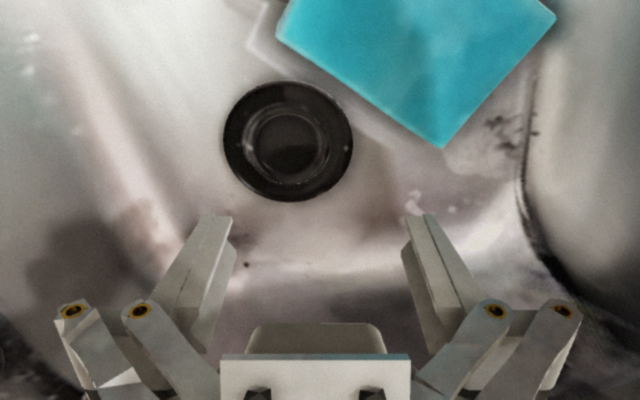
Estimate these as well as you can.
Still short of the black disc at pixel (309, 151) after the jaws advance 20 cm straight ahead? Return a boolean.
false

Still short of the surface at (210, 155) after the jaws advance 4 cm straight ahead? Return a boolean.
true

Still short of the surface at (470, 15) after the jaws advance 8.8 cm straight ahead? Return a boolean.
false

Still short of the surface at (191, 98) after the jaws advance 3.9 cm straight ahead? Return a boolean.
true

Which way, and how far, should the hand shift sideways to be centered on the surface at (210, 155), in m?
0.070 m to the left

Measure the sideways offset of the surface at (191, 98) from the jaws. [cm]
7.5 cm to the left

